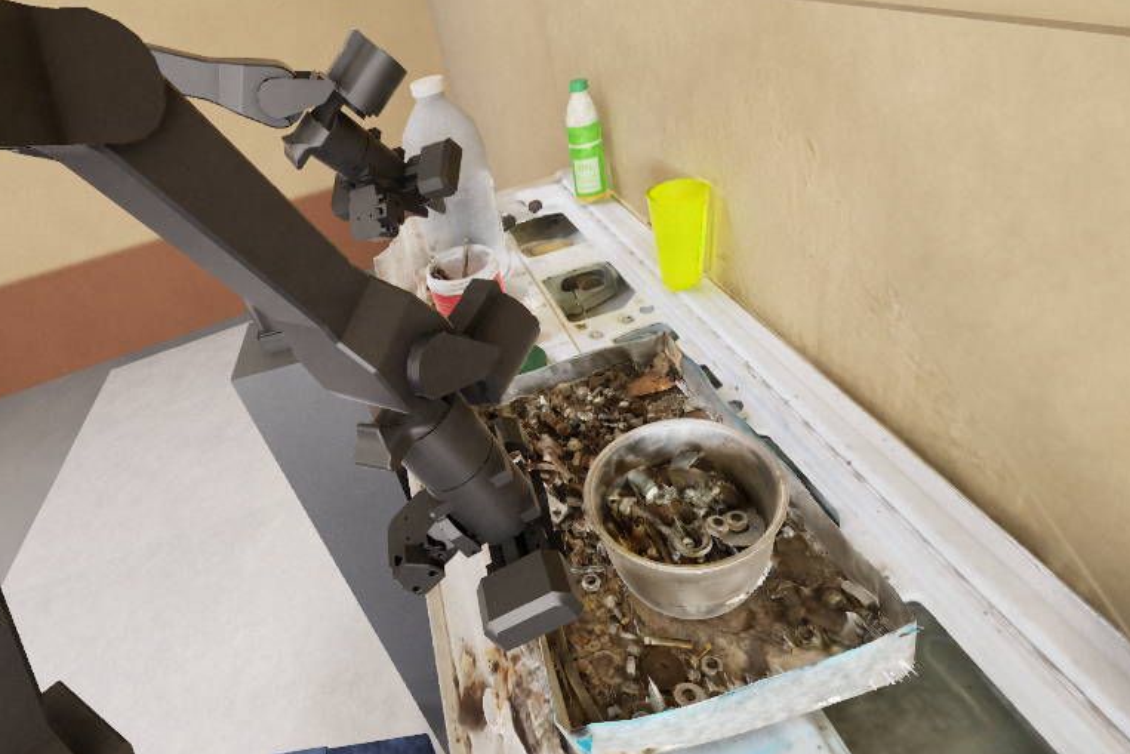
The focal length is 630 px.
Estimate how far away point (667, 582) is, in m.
0.429
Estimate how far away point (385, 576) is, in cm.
99.0
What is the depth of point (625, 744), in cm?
41.7
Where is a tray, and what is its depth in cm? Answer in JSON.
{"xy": [747, 714], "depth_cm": 41.4}
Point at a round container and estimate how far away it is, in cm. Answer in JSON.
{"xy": [630, 449], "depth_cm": 50.7}
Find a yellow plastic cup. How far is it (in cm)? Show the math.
Pixel: (673, 240)
Edges: (678, 179), (678, 289)
Size in pixels = 289 - 179 = 110 px
Physical size ≈ 13.8 cm
Distance = focal length * physical size / size in pixels = 630 * 13.8 / 110 = 79.0 cm
